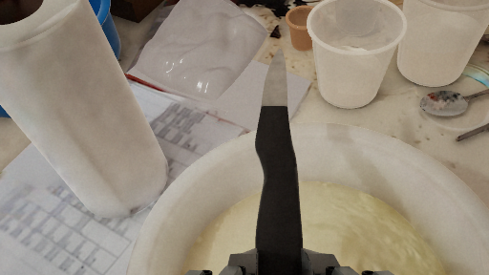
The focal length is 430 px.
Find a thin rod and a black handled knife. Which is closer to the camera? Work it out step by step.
Thin rod: pixel (465, 136), depth ~ 49.1 cm
Black handled knife: pixel (275, 138), depth ~ 26.8 cm
Depths: 26.8 < 49.1
Answer: black handled knife
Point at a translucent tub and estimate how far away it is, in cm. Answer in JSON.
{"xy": [360, 40], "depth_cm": 55.1}
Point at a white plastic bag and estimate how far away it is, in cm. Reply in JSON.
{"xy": [192, 56], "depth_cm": 57.1}
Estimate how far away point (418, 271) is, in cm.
31.4
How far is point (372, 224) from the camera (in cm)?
33.6
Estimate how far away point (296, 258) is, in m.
0.217
